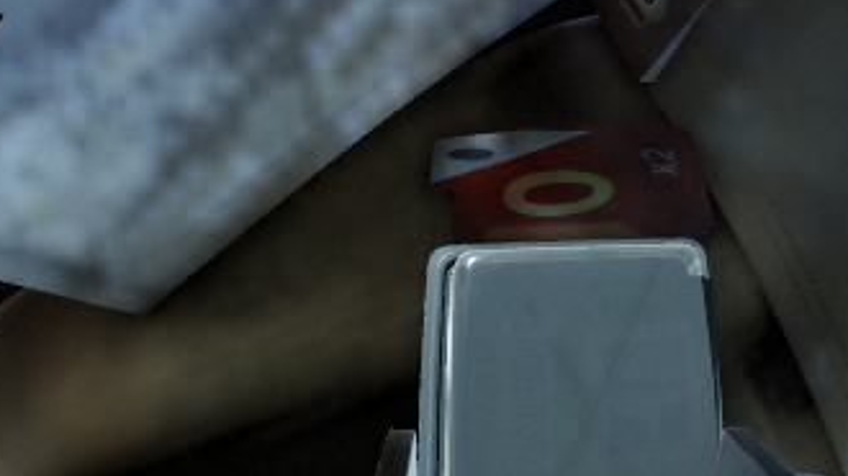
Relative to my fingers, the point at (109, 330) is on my left.
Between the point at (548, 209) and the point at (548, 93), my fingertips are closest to the point at (548, 209).
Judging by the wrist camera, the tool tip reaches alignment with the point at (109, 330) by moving up.
